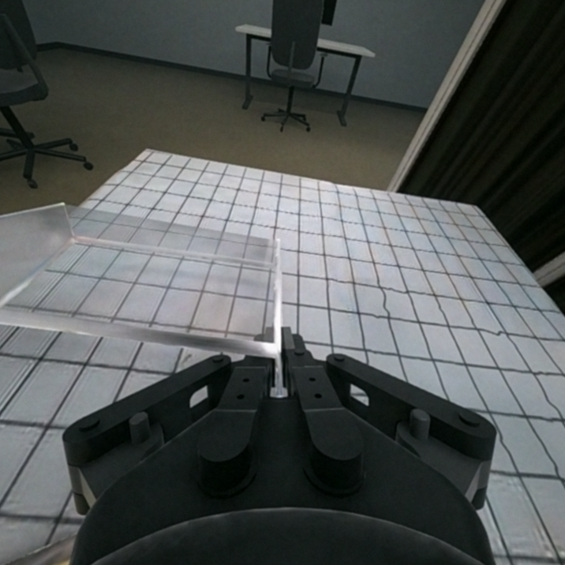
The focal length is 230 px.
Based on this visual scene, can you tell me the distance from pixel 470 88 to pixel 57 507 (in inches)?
36.74

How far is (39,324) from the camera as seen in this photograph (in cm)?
8.0

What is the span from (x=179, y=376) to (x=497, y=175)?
83.8cm

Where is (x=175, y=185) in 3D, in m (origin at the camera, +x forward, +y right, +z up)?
(0.398, -0.190, 0.174)

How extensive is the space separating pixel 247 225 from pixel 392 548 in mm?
359

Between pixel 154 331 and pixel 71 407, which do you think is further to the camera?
pixel 71 407

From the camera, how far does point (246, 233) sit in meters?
0.34

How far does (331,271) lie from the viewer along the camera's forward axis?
31.6cm

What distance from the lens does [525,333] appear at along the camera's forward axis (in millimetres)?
295

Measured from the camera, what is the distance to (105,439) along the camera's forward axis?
0.208 ft

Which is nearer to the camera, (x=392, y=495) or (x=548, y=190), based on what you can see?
(x=392, y=495)

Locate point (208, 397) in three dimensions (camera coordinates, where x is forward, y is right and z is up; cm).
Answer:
(10.2, -3.4, -5.2)

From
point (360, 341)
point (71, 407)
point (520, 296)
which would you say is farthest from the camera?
point (520, 296)

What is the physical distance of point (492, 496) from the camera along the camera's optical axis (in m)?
0.18

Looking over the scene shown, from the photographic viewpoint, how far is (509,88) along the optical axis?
1.683ft

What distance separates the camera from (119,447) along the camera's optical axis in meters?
0.07

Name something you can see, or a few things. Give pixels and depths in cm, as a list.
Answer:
- clear plastic stand [69,276]: 10.9 cm

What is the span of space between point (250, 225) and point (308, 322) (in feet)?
0.61
